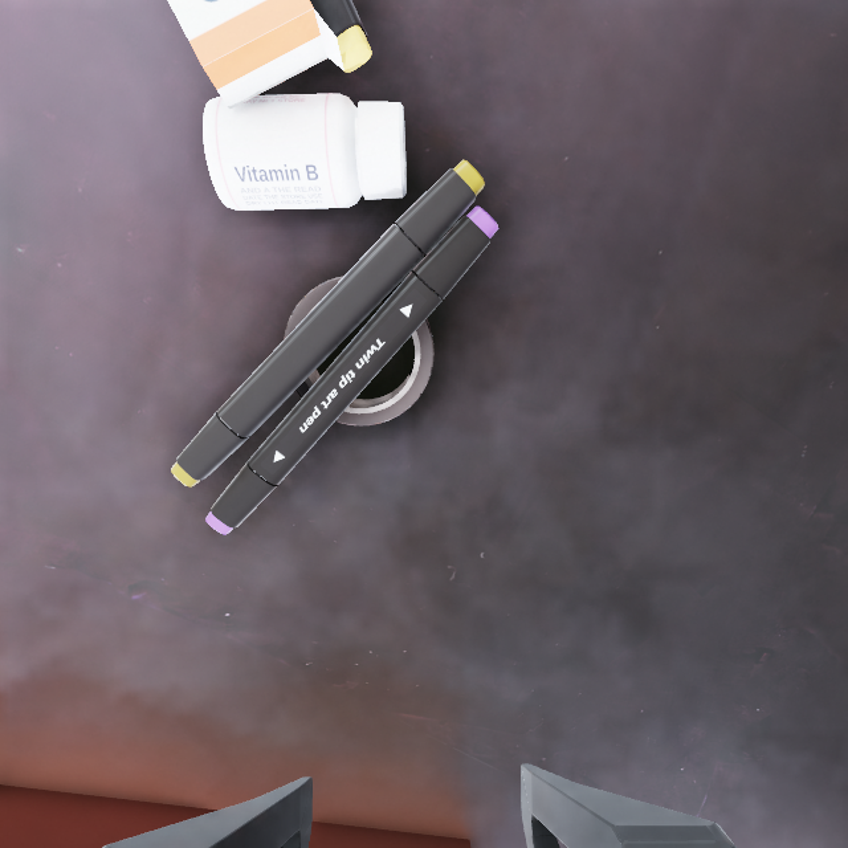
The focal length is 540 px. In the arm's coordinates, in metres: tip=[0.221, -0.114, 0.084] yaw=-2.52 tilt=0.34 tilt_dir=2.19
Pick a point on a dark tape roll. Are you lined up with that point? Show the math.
Dark tape roll: at (388, 411)
Spot straight below the gripper: (420, 604)
Offset right in the image ≈ -0.011 m
Offset up in the image ≈ 0.094 m
Image right, in the arm's axes = (cos(yaw), sin(yaw)) = (cos(-2.52), sin(-2.52)) = (-0.813, -0.582)
Image up, in the arm's axes = (-sin(yaw), cos(yaw)) = (0.582, -0.813)
Move = offset right × image right + offset up × image up = -0.011 × (-0.813, -0.582) + 0.094 × (0.582, -0.813) = (0.064, -0.070) m
Goal = tip + move = (0.221, -0.114) + (0.064, -0.070) = (0.285, -0.184) m
Distance to move = √(0.064² + (-0.070)²) = 0.095 m
Lined up (within 0.02 m)? 0.095 ≥ 0.02, so no
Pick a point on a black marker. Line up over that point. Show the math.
Black marker: at (300, 427)
Spot straight below the gripper: (420, 604)
Offset right in the image ≈ -0.042 m
Offset up in the image ≈ 0.092 m
Image right, in the arm's axes = (cos(yaw), sin(yaw)) = (cos(-2.52), sin(-2.52)) = (-0.813, -0.582)
Image up, in the arm's axes = (-sin(yaw), cos(yaw)) = (0.582, -0.813)
Move = offset right × image right + offset up × image up = -0.042 × (-0.813, -0.582) + 0.092 × (0.582, -0.813) = (0.088, -0.050) m
Goal = tip + move = (0.221, -0.114) + (0.088, -0.050) = (0.309, -0.164) m
Distance to move = √(0.088² + (-0.050)²) = 0.101 m
Lined up already (within 0.02 m)? 0.101 ≥ 0.02, so no
